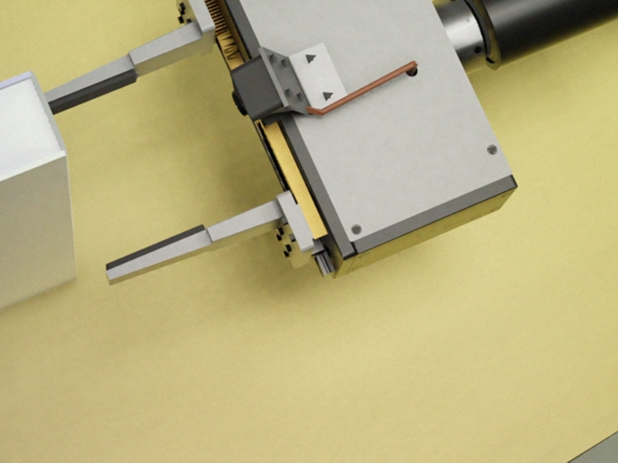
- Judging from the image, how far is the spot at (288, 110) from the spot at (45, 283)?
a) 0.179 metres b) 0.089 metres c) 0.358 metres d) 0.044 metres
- a)
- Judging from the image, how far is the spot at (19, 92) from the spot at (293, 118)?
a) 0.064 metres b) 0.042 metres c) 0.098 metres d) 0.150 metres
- d)
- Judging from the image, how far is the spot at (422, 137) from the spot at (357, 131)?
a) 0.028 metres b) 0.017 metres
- a)
